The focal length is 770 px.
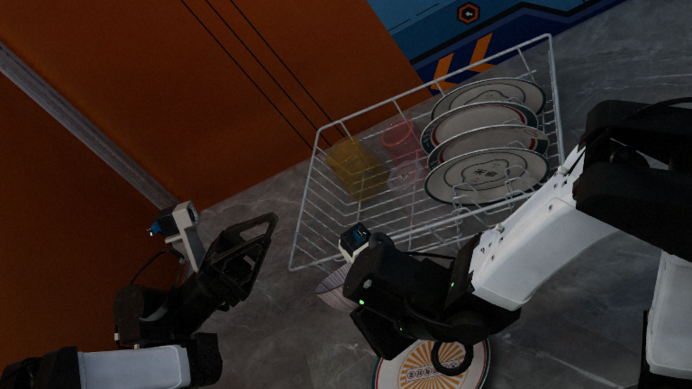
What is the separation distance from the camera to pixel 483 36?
4.620 ft

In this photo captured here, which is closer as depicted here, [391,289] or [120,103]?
[391,289]

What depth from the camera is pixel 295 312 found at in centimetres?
129.3

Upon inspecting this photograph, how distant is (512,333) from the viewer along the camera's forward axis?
40.08 inches

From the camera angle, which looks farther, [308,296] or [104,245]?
[104,245]

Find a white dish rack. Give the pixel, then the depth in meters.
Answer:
[561,163], 0.999 meters

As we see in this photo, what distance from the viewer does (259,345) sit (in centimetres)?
129.1

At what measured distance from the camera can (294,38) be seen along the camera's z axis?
4.649 ft

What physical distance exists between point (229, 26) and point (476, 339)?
880mm

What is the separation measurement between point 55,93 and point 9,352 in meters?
0.519

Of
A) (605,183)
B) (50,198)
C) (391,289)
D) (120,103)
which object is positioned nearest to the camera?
(605,183)

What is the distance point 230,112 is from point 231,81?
0.074m

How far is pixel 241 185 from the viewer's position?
1.669m

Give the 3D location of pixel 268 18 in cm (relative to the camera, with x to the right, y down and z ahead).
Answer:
(-14.0, -31.8, 139.0)

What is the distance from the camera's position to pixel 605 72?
124.2 cm

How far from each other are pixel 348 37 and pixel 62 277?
66.6 cm

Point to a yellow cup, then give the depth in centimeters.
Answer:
(345,164), 128.2 centimeters

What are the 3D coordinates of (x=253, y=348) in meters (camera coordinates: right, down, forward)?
(-0.155, 0.258, 1.295)

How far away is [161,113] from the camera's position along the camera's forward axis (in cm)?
153.9
